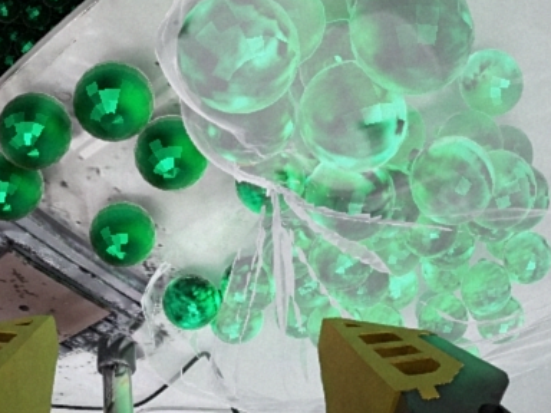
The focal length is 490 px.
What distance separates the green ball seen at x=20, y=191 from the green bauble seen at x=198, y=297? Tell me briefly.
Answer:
Roughly 18 centimetres in a straight line.
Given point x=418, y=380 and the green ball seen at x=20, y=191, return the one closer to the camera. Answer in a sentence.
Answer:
The nearer one is point x=418, y=380.
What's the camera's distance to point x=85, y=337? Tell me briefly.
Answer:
Roughly 45 centimetres.
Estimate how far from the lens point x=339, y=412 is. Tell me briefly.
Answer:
Roughly 13 centimetres from the viewpoint.
